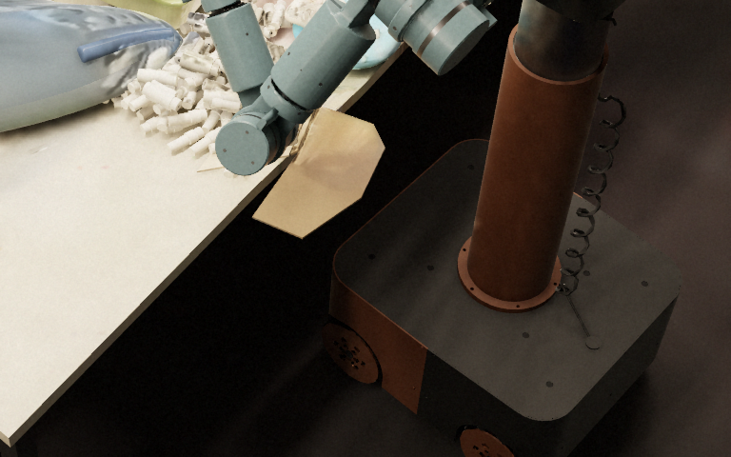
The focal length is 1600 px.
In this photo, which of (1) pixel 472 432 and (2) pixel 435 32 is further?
(1) pixel 472 432

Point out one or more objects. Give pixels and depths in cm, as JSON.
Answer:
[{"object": "cardboard", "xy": [338, 165], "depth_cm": 245.8}, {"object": "white cylinder", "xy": [146, 76], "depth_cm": 245.9}]

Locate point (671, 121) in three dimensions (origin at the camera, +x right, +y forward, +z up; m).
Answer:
(0.685, 3.577, 0.240)

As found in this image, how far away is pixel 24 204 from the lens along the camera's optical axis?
93.66 inches

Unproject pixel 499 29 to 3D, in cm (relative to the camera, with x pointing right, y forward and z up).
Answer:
(31.2, 372.3, 46.2)

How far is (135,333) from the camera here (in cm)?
313.6

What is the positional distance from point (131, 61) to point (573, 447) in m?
1.107

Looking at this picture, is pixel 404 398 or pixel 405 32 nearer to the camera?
pixel 405 32

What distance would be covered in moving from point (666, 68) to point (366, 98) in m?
0.705

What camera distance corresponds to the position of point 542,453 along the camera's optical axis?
2.827 metres

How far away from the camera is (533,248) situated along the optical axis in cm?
275.1

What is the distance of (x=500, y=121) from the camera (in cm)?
257.0

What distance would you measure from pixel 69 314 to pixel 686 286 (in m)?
1.494

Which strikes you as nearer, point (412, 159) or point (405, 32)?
point (405, 32)

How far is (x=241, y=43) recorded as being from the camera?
6.939 feet

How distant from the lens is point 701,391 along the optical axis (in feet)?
10.279

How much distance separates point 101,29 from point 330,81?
0.571m

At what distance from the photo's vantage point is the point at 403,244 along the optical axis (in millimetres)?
2954
